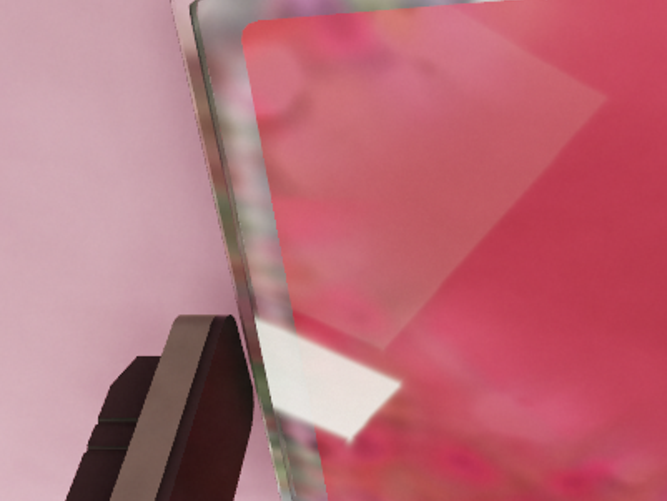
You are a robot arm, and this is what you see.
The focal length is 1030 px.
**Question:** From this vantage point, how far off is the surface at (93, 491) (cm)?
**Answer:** around 12.8 cm

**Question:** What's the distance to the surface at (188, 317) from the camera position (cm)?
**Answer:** around 14.3 cm

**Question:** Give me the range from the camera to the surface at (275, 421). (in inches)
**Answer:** around 6.2 in

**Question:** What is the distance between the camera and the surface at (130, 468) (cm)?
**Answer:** around 12.5 cm

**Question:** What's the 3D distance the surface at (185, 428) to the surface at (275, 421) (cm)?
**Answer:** around 3.2 cm

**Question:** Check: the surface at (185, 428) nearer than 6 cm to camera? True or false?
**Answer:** false

